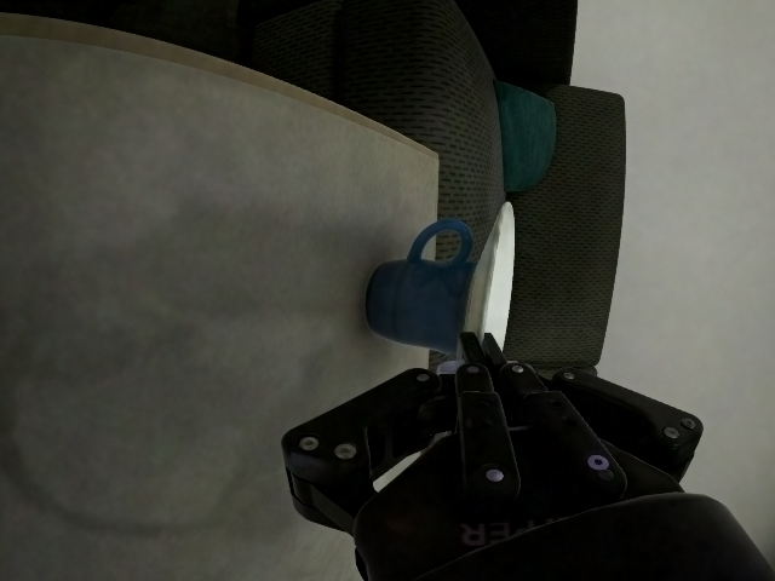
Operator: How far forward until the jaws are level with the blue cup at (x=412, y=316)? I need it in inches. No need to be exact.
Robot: 2
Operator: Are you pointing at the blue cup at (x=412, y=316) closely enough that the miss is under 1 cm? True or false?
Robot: false
